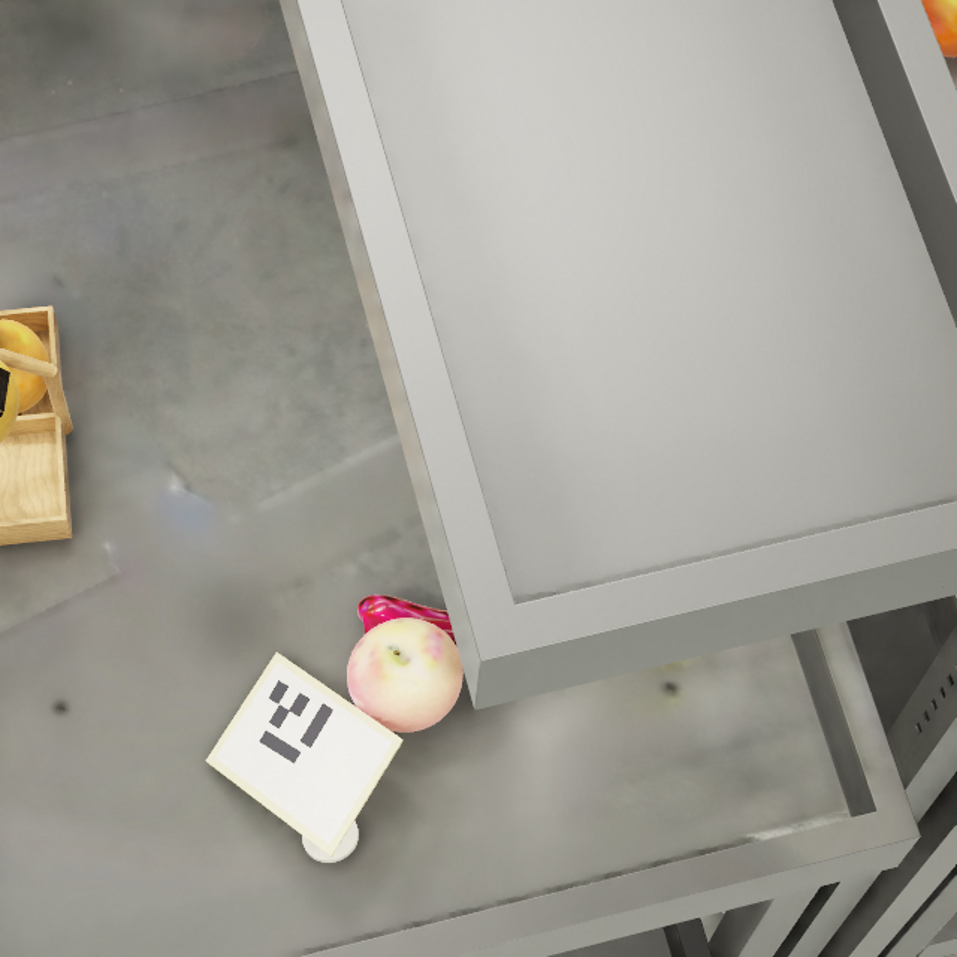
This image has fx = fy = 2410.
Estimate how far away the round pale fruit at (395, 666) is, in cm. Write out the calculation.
True size ≈ 8.3 cm
Edge pixels: (359, 642), (454, 705)
Apparent size = sqrt((454 - 359)^2 + (705 - 642)^2) = 114 px
Depth = focal length * true size / apparent size = 2410 * 8.3 / 114 = 175.5 cm
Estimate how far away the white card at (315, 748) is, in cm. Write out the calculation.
True size ≈ 9.7 cm
Edge pixels: (273, 811), (348, 702)
Apparent size = sqrt((348 - 273)^2 + (811 - 702)^2) = 132 px
Depth = focal length * true size / apparent size = 2410 * 9.7 / 132 = 177.1 cm
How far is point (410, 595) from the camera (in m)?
1.833
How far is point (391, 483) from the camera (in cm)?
187.0
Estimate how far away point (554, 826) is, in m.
1.765
